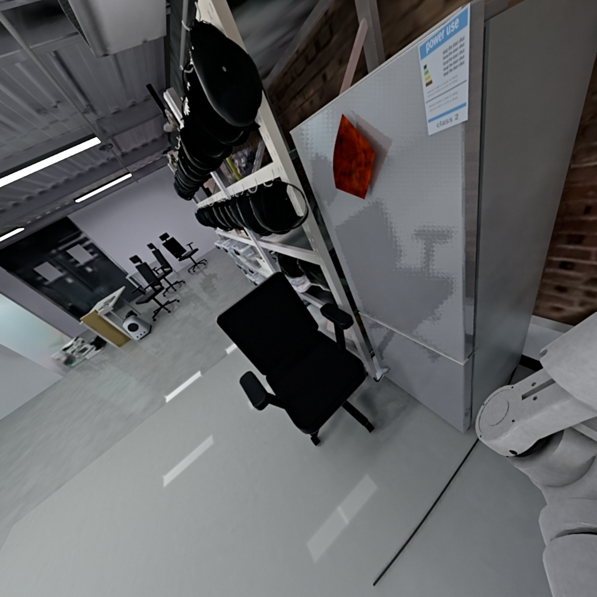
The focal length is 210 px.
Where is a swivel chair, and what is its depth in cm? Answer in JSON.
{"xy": [277, 309], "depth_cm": 118.1}
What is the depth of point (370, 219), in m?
0.662
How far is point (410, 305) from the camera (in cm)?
77.1
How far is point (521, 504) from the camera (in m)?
0.868
